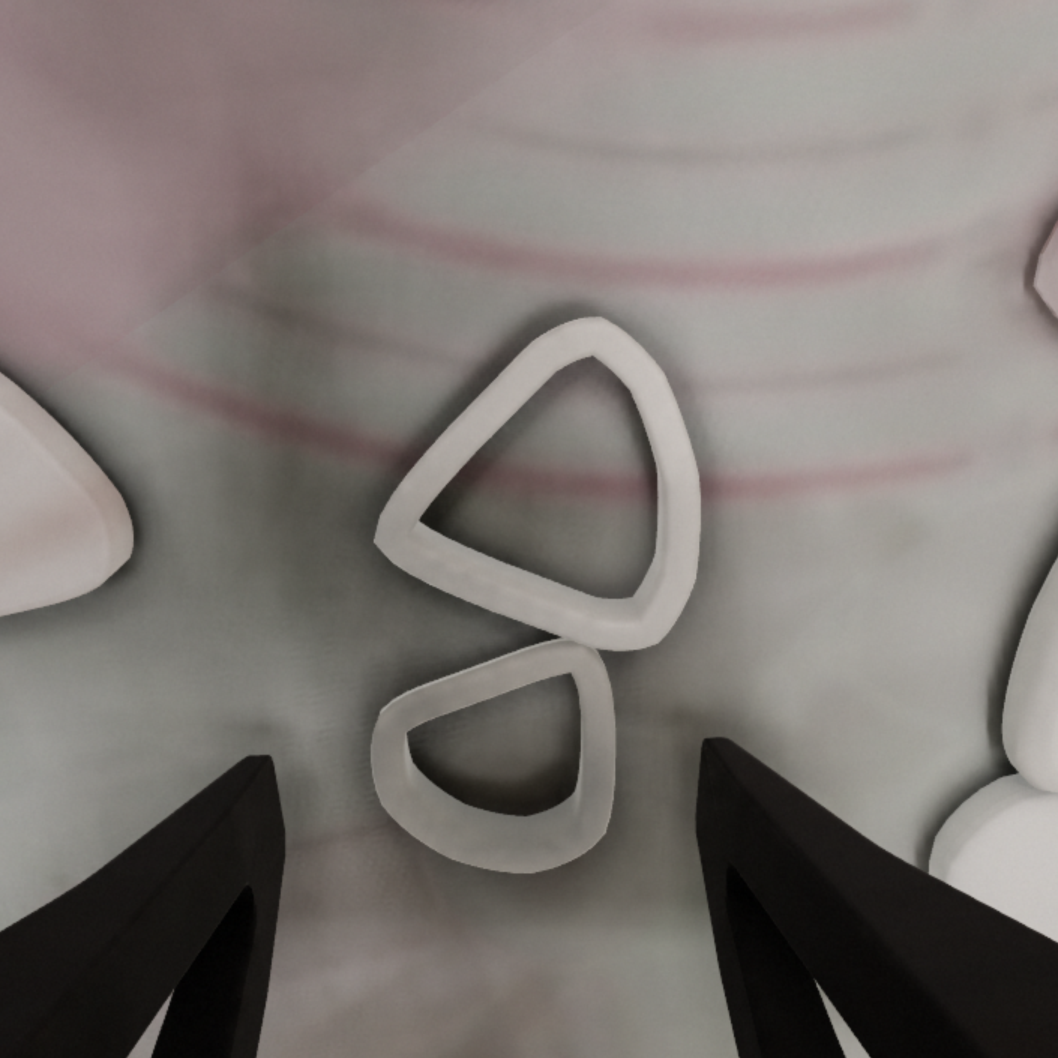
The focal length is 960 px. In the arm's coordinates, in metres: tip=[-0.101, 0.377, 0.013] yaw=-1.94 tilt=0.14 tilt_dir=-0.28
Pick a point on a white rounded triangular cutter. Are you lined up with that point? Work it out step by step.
White rounded triangular cutter: pixel (465, 435)
Spot straight below the gripper: (491, 731)
Gap right in the image ≈ -0.001 m
Gap up in the image ≈ 0.042 m
Image right, in the arm's axes = (cos(yaw), sin(yaw)) = (cos(-1.94), sin(-1.94)) = (-0.361, -0.933)
Image up, in the arm's axes = (-sin(yaw), cos(yaw)) = (0.933, -0.361)
Move = gap right × image right + gap up × image up = -0.001 × (-0.361, -0.933) + 0.042 × (0.933, -0.361) = (0.040, -0.014) m
New position = tip + move = (-0.101, 0.377) + (0.040, -0.014) = (-0.061, 0.363) m
Length of the move = √(0.040² + (-0.014)²) = 0.042 m
Lined up (within 0.02 m)? 0.042 ≥ 0.02, so no
